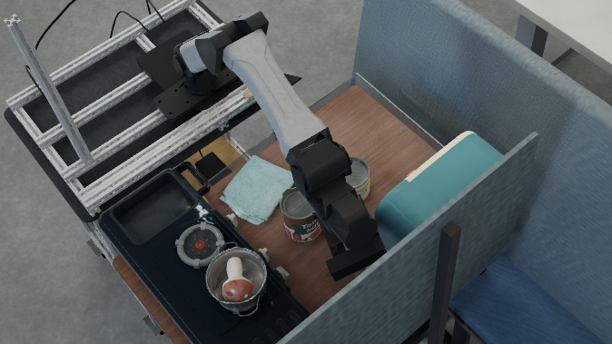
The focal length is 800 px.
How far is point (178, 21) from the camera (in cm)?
178.7
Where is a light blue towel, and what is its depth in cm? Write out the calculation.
Position in the image: (259, 194)
Opposite edges: (237, 215), (275, 165)
Size in pixels = sqrt((275 - 237)**2 + (215 - 165)**2) = 63 px
Physical size ~ 12.0 cm
Distance from the camera = focal length * physical size / size in pixels = 800 * 12.0 / 63 = 152.4 cm
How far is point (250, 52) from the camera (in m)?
1.158
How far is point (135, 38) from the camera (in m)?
1.742
